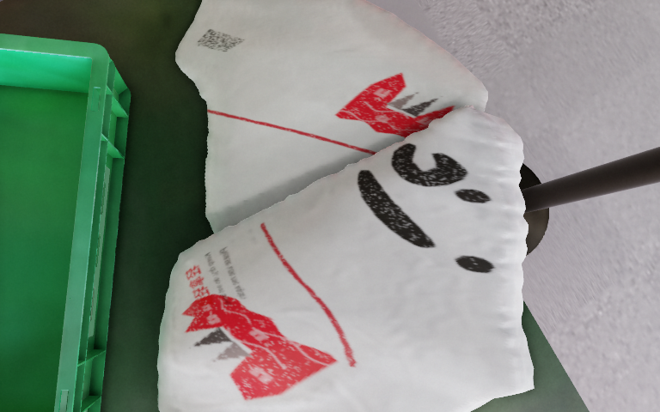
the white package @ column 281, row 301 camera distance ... 562 mm
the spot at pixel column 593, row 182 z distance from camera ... 1115 mm
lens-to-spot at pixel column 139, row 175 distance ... 644 mm
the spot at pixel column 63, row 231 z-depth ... 617 mm
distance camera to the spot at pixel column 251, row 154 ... 631 mm
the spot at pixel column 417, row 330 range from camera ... 598 mm
